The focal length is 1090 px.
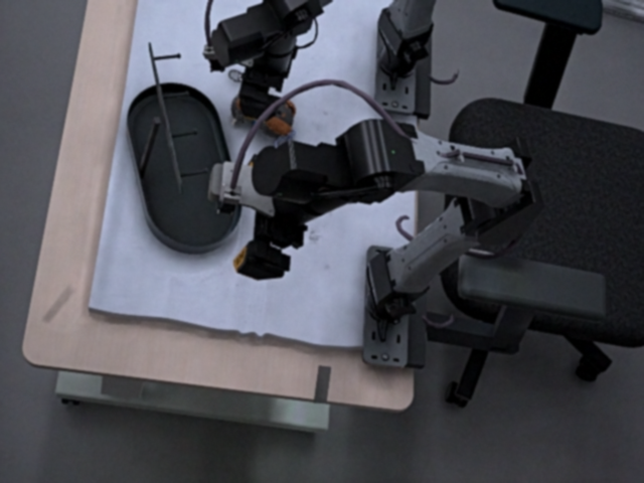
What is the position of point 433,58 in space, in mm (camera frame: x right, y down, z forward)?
(281, -462, 2764)

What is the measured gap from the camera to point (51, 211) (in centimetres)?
171.2

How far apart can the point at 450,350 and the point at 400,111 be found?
0.746 metres

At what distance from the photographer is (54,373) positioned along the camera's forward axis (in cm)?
223.0

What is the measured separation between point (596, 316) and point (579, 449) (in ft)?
2.342

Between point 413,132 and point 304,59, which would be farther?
point 304,59

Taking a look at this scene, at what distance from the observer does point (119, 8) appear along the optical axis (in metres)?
1.893

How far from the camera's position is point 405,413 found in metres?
2.359

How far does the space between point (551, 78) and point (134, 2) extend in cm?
84.5

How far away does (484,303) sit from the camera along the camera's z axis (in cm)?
202.0

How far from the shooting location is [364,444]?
2310 mm

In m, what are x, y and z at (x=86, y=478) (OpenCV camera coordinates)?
(-0.467, 0.469, 2.159)

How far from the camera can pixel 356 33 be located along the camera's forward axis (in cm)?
195.6

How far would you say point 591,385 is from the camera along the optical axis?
2482mm

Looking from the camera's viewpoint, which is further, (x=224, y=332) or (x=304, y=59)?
(x=304, y=59)

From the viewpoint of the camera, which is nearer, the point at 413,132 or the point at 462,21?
the point at 413,132

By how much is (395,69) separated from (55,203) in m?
0.621

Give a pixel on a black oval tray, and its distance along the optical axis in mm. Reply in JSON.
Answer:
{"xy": [174, 115], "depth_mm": 1803}
